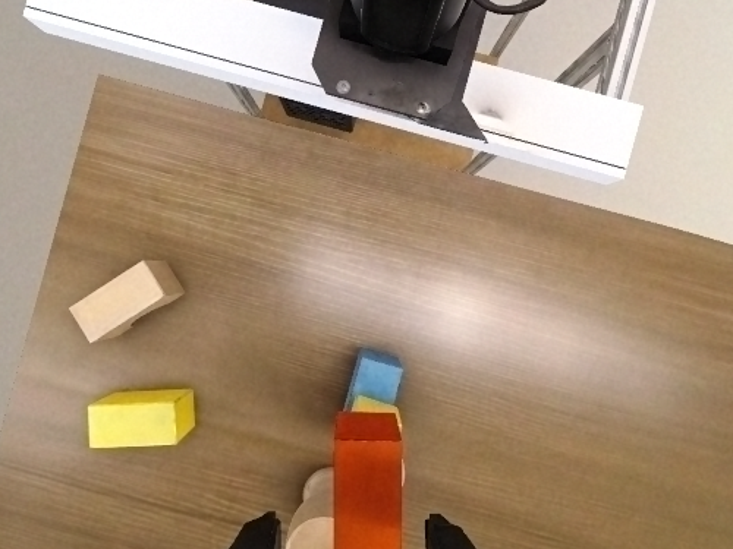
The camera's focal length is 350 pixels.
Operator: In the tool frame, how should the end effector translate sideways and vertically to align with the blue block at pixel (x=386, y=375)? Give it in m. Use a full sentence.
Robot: Move the gripper 0.022 m to the right and 0.026 m up.
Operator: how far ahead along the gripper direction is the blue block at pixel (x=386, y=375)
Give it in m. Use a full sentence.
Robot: Measured along the approach axis, the fingertips are short of the blue block at pixel (x=386, y=375) by 0.109 m.
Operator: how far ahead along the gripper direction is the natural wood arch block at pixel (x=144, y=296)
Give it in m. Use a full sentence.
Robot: Measured along the approach axis, the fingertips are short of the natural wood arch block at pixel (x=144, y=296) by 0.113 m.
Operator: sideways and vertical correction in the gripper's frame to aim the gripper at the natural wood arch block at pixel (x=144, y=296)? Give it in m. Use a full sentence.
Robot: It's 0.143 m to the left and 0.079 m up in the gripper's frame.
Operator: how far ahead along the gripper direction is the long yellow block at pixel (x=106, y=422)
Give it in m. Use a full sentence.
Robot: Measured along the approach axis, the fingertips are short of the long yellow block at pixel (x=106, y=422) by 0.112 m.
